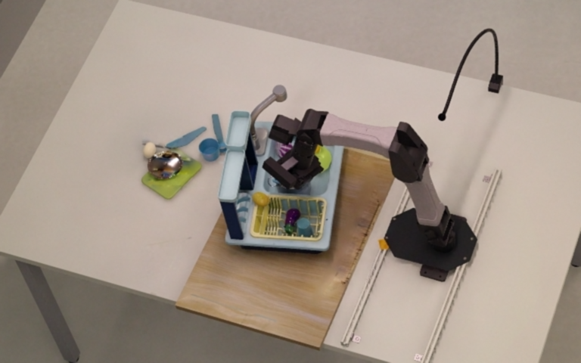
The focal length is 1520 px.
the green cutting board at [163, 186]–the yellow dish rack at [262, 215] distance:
1 foot
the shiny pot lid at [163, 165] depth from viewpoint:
14 feet
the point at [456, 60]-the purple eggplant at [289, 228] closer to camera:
The purple eggplant at [289, 228]
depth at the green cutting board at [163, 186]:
14 feet
